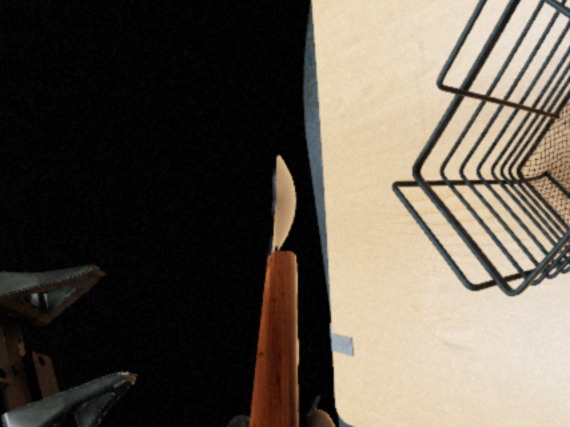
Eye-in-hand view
Operator: Give me the range from the camera to point (x=234, y=412). (in metres) Tell me briefly.
Robot: The camera's distance to point (x=234, y=412) comes out to 1.40 m.
Operator: Give the depth of point (x=447, y=170) relative to the camera. (in metres) Tell me briefly.
Robot: The camera depth at point (x=447, y=170) is 0.37 m.
Operator: Depth-wise, which is further back, point (x=263, y=134) or point (x=118, y=132)? Use a full sentence.
Robot: Depth comparison of point (x=263, y=134) and point (x=118, y=132): the farther is point (x=263, y=134).
Operator: In terms of distance to the camera, which is greater: point (x=350, y=398) or point (x=498, y=375)? Use a full sentence.
Robot: Of point (x=350, y=398) and point (x=498, y=375), the one sitting further away is point (x=350, y=398).
